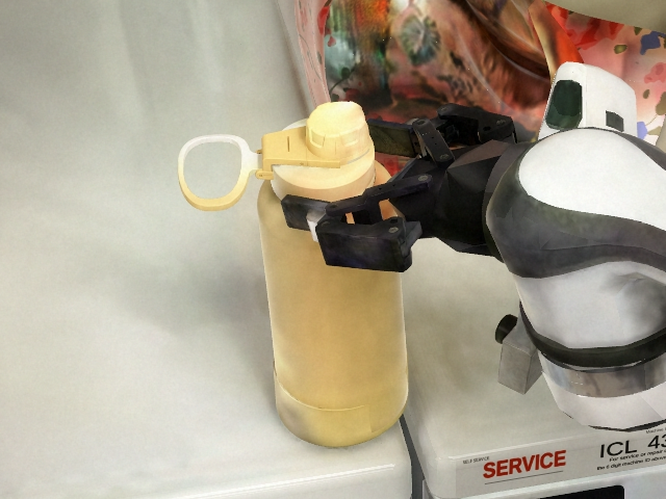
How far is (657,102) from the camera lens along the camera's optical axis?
186.7 centimetres

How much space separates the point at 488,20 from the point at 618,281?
1.831ft

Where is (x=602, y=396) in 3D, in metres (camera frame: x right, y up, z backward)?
(0.147, -0.081, -1.371)

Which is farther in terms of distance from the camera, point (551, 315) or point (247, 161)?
point (247, 161)

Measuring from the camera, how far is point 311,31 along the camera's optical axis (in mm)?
1922

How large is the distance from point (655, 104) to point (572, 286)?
1.874ft

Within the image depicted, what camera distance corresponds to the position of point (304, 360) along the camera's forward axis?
1.68 m

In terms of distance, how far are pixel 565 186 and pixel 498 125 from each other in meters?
0.27

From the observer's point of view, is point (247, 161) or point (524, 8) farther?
point (524, 8)

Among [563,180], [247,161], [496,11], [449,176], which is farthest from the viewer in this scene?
[496,11]

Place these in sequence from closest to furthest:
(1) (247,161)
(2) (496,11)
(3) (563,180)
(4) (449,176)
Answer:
(3) (563,180)
(4) (449,176)
(1) (247,161)
(2) (496,11)

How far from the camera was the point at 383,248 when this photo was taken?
1.51 metres

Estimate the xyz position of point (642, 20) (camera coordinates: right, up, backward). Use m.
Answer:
(0.241, 0.178, -1.949)

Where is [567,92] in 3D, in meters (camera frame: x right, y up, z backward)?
(0.138, 0.093, -1.478)

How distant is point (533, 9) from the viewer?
1.84 meters

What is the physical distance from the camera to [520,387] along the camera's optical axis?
1.53 m

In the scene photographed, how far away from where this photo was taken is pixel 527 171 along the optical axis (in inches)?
52.28

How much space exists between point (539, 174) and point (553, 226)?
0.03 meters

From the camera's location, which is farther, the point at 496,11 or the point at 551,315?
the point at 496,11

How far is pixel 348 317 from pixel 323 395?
3.05 inches

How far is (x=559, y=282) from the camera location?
1.32 meters

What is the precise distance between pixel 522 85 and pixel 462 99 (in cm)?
4.7

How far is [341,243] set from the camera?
1.52 metres
